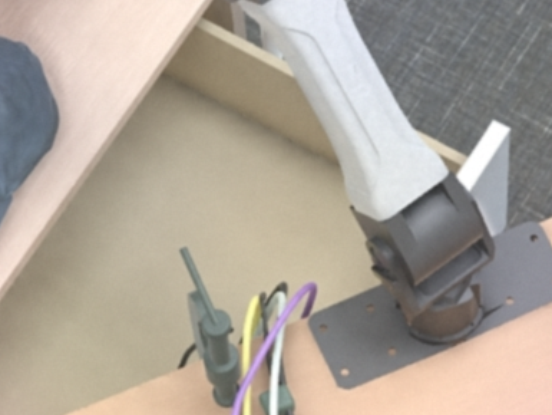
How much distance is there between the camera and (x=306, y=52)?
93.70 inches

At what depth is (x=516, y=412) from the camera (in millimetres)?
2518

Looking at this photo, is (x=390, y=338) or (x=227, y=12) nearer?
(x=390, y=338)

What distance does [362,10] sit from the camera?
3563 mm

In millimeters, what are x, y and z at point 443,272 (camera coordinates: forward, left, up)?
(2498, -126, -49)

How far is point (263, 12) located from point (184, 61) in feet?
1.882

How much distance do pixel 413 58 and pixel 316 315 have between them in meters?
1.008

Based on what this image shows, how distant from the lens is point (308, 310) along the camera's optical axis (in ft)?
8.513

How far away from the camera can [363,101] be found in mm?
2403

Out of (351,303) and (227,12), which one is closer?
(351,303)

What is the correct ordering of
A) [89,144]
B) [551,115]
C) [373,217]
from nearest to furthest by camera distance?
[373,217], [89,144], [551,115]

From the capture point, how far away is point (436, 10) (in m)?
3.558

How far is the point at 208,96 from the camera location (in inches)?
116.86

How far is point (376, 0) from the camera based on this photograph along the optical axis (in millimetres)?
3567

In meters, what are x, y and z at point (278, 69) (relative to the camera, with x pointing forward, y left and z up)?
(2.834, -0.002, 0.117)

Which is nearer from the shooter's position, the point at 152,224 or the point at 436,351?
the point at 436,351

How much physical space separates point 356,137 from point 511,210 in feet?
3.476

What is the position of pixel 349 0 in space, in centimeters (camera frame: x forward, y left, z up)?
(356.9, -7.9, 22.2)

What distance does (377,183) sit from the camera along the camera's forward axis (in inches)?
95.33

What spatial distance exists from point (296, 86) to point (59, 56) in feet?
0.682

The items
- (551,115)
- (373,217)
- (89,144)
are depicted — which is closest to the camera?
(373,217)

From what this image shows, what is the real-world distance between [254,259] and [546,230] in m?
0.384
